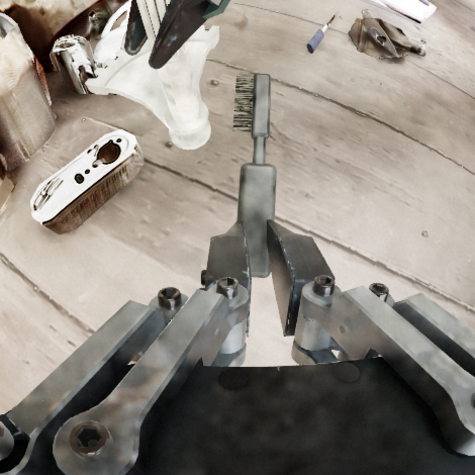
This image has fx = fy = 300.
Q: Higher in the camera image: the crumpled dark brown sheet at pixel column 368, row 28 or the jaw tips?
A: the crumpled dark brown sheet at pixel column 368, row 28
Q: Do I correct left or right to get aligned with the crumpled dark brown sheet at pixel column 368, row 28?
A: right
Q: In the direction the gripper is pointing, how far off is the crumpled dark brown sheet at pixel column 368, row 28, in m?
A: 0.333 meters
